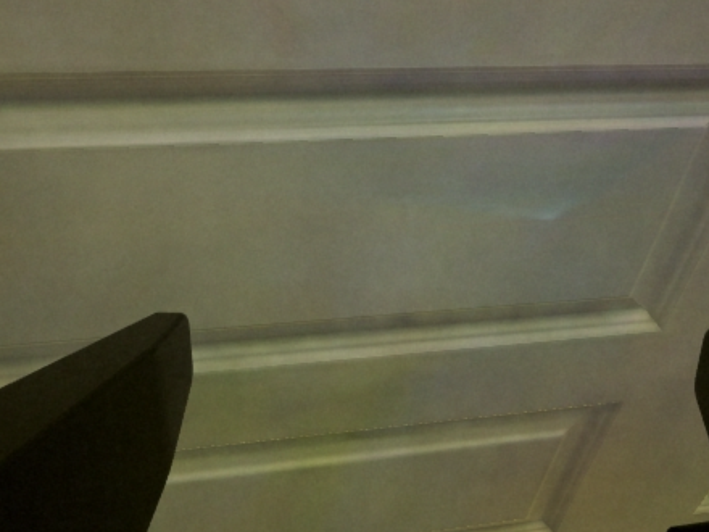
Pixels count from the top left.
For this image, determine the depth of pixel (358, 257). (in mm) 540 mm.
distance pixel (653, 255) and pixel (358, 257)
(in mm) 229 mm.
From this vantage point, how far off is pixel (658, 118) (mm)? 507 mm.
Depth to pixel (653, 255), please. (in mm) 600 mm.
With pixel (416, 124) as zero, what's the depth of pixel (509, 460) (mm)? 295 mm.
